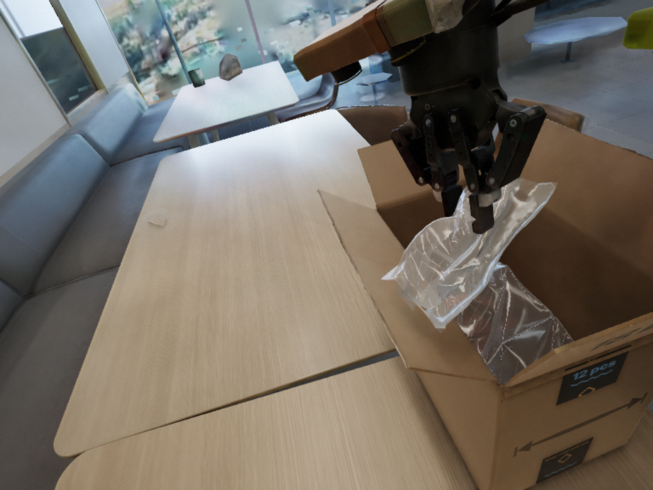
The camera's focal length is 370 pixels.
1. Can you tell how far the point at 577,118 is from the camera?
133.9 cm
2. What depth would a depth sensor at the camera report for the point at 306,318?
80.1 cm
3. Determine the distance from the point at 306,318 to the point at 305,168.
75.4 cm
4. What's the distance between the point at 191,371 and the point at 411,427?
43.9 cm
